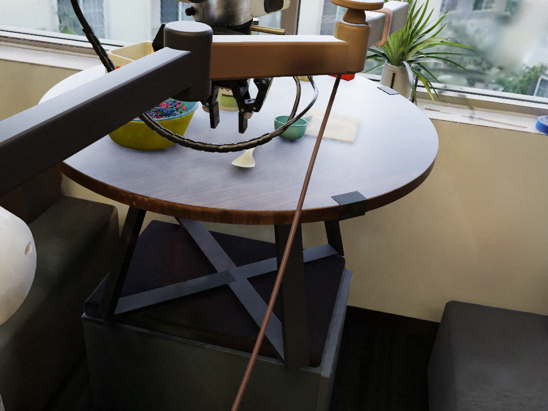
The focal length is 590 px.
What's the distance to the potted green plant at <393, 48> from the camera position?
Depth: 5.6 ft.

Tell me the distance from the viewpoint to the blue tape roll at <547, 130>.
It's roughly 5.6 ft from the lens.

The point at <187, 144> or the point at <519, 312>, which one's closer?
The point at <187, 144>, by the look of it.

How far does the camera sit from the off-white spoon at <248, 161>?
It's roughly 3.2 ft from the lens.

